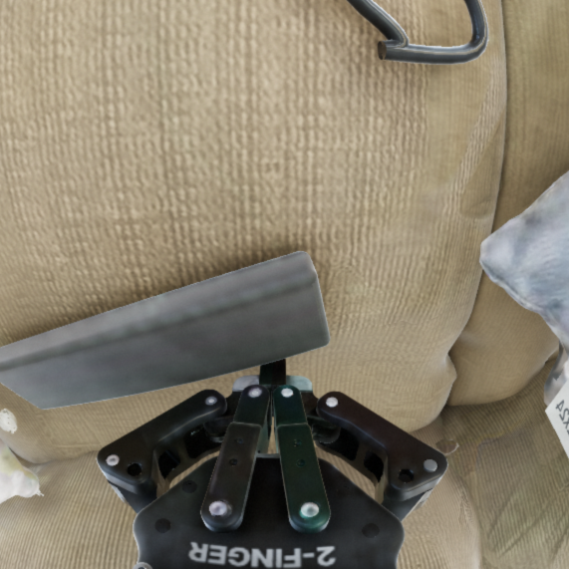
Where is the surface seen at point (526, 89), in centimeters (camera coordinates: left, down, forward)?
(-13.8, -10.9, 11.8)

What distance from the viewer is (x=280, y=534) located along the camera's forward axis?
0.237 ft

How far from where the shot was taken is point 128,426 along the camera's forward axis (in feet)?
0.630

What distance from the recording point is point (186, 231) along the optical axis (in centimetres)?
12.2

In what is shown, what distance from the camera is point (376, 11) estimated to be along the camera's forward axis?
73mm

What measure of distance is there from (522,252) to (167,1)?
16.6 centimetres

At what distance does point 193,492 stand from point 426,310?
5.71 inches

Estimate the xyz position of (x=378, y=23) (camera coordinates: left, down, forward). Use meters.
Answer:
(-0.031, -0.086, 0.077)

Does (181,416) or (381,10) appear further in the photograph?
(181,416)

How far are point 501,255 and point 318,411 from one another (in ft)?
0.330

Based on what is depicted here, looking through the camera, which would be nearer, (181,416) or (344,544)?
(344,544)

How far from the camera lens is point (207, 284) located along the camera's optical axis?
0.119 metres

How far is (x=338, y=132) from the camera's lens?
0.110 m

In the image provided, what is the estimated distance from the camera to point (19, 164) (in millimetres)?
92

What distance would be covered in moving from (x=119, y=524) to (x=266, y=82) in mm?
247

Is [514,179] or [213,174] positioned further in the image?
[514,179]

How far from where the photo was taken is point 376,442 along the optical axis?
0.336ft
